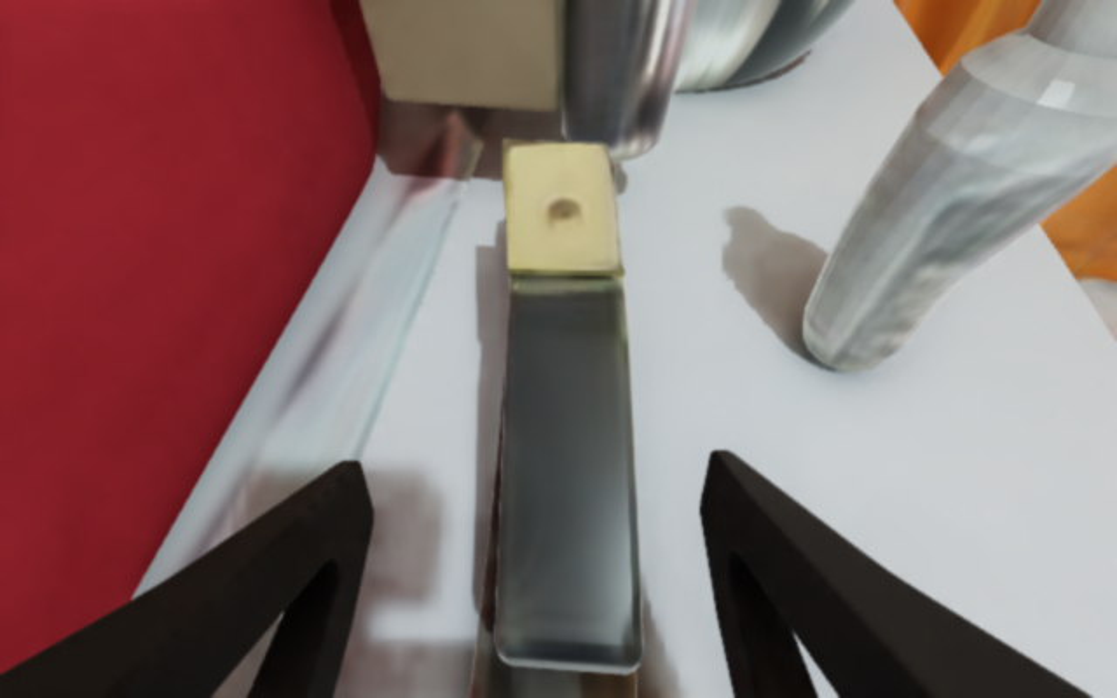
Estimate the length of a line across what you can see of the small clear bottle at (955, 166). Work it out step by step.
Physical size ≈ 3.5 cm
Edges: (912, 116), (1017, 238)
Apparent size = √((1017 − 912)² + (238 − 116)²) = 161 px
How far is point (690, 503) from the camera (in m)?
0.132
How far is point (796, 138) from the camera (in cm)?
22.9
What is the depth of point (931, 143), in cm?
10.4
